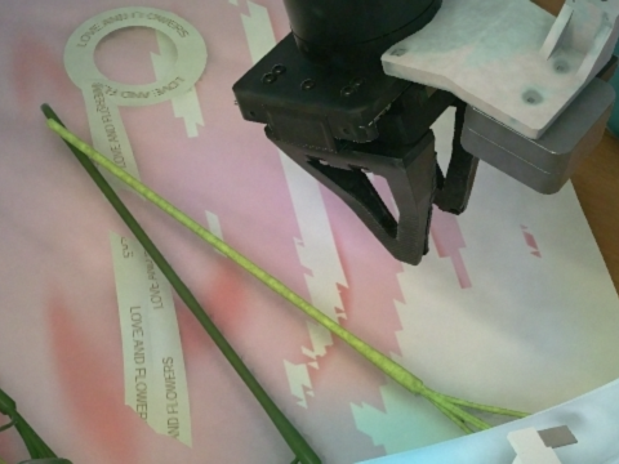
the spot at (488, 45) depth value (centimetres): 54.9
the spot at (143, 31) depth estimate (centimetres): 84.6
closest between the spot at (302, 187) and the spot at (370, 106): spot at (370, 106)
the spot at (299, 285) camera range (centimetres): 73.5
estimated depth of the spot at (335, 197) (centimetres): 77.1
